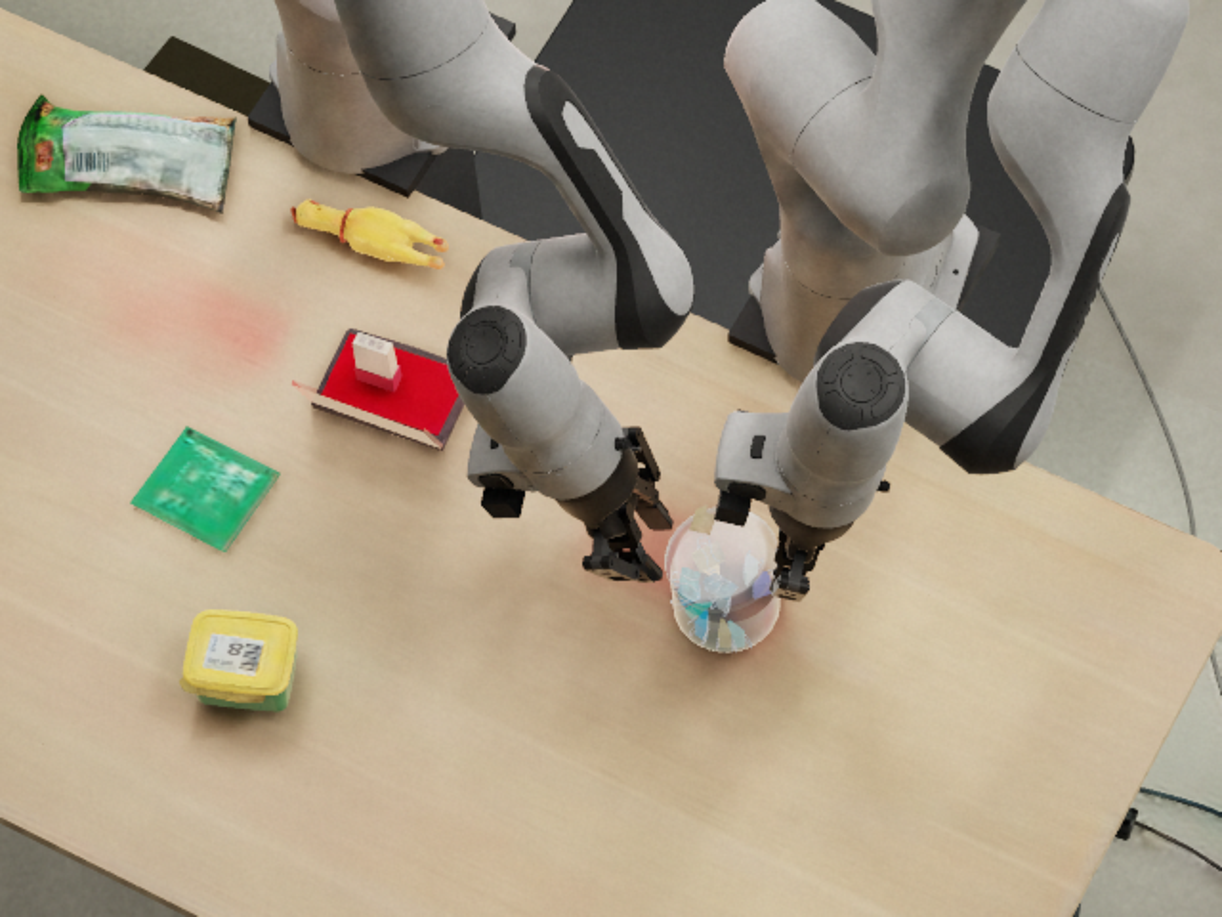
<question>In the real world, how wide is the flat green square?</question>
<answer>About 10 centimetres.</answer>
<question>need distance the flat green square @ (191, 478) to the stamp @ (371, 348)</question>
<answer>About 20 centimetres.</answer>
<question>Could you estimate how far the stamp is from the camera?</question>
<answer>About 367 centimetres.</answer>
